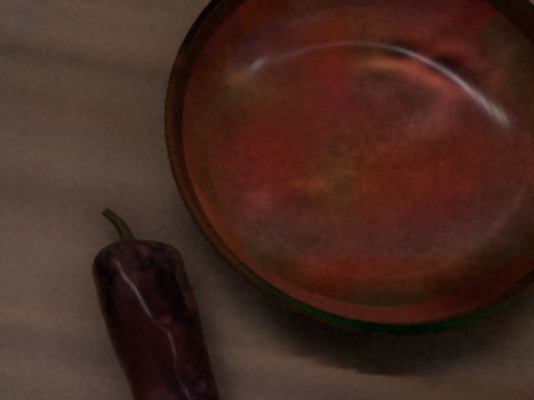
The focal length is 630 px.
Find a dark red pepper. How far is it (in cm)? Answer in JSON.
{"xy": [144, 342], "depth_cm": 27.3}
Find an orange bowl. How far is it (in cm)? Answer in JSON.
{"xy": [360, 110], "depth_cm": 34.4}
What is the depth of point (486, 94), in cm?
34.6
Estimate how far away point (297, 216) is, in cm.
32.4
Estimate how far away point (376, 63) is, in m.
0.353
